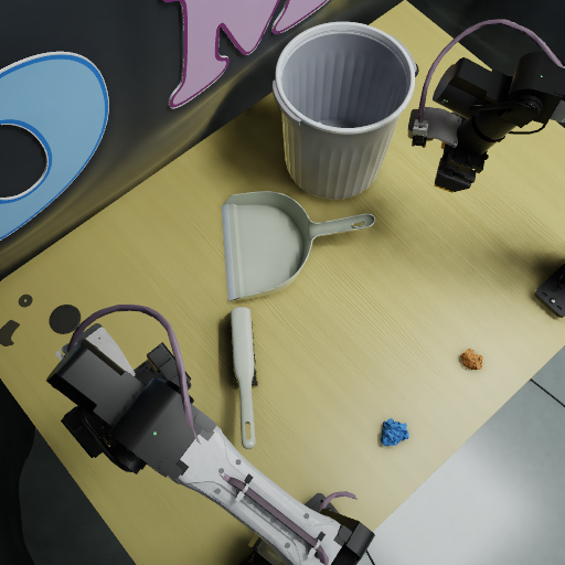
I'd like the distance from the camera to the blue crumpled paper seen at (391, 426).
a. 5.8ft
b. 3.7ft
b
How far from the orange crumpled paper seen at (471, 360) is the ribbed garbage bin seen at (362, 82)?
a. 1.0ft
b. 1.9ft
b
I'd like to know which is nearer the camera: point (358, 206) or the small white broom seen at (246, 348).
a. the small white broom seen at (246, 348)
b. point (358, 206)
a
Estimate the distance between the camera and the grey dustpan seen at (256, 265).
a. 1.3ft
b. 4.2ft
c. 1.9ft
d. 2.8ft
b
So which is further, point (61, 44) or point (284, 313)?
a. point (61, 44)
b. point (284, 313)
b
